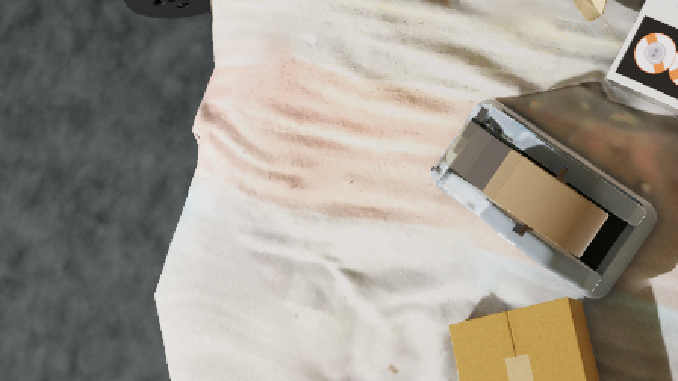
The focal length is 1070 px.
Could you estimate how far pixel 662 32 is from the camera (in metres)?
0.976

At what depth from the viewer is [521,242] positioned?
92.8 cm

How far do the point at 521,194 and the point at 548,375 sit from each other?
6.73 inches

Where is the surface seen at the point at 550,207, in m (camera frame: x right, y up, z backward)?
(0.178, -0.015, -0.891)

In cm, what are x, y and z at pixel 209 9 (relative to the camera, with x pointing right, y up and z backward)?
(-21.2, 29.7, -176.5)

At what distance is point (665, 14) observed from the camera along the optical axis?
977 millimetres

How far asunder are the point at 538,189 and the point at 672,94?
0.586 ft

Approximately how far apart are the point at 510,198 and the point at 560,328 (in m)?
0.135

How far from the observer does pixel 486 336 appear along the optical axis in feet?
3.207

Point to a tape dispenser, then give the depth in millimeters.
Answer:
(572, 212), 893 millimeters

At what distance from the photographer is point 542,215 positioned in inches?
35.14

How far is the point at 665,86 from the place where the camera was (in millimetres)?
967

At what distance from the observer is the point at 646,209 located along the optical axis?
96.2 cm

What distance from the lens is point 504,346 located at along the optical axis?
38.13 inches
